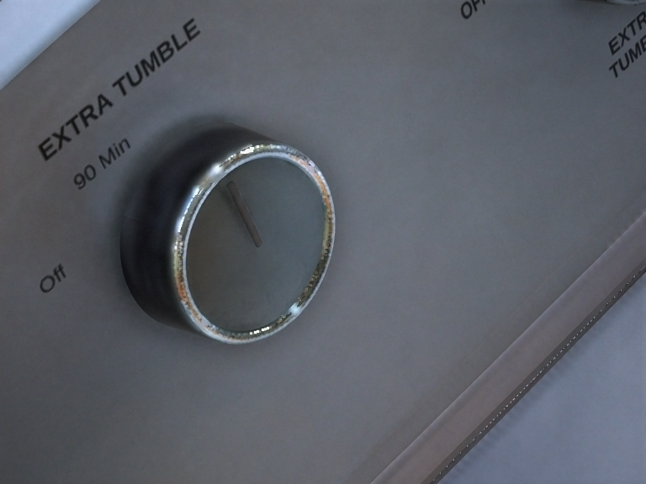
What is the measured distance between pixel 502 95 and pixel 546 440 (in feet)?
0.333

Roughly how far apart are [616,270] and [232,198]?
0.173 metres

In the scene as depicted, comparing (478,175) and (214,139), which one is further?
(478,175)

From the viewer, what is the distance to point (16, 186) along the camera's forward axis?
0.470 meters

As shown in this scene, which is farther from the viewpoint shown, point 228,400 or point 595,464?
point 595,464

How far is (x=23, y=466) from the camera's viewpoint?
49.1cm

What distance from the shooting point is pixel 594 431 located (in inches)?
23.62

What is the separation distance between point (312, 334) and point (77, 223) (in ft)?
0.276

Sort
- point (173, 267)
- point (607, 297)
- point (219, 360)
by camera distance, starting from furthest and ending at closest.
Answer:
point (607, 297), point (219, 360), point (173, 267)

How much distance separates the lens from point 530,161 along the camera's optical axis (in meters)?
0.582

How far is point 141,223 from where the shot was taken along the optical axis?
485 mm

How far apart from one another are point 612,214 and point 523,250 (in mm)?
38

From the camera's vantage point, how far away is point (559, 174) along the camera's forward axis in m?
0.592

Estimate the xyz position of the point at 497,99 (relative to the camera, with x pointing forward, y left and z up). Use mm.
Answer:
(568, -47, 38)

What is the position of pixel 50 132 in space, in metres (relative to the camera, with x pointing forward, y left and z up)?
(0.473, 0.061, 0.025)

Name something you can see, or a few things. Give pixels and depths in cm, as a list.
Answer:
- dryer knob (249, 201): 48.8 cm

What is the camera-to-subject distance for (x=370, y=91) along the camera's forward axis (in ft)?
1.758

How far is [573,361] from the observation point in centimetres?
61.3
